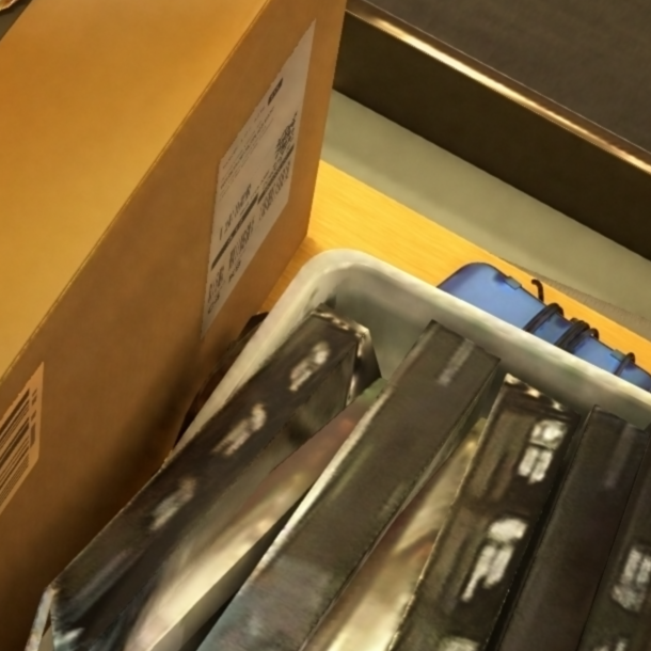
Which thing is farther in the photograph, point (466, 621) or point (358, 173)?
point (358, 173)

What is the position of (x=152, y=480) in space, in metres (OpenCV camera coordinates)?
(-0.080, 0.072, 1.122)

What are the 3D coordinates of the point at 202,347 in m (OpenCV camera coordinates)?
(-0.066, 0.012, 1.287)

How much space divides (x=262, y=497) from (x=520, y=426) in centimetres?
14.0

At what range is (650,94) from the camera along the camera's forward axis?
9.168 feet

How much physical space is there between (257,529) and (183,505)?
0.04 meters

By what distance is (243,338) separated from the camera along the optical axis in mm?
1310

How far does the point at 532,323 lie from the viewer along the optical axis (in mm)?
1346

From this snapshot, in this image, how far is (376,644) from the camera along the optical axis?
1072 mm

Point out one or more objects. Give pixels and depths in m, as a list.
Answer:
- black carton [409,616]: 1.084 m

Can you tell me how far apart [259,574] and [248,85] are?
0.764 feet

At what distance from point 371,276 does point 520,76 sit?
158.8cm

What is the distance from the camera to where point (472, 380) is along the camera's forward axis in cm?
120.4

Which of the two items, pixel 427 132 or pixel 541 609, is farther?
pixel 427 132

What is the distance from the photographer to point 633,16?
9.386 feet

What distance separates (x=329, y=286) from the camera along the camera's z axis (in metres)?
1.24

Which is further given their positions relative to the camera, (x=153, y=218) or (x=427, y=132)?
(x=427, y=132)

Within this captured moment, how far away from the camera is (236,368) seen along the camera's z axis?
1188 mm
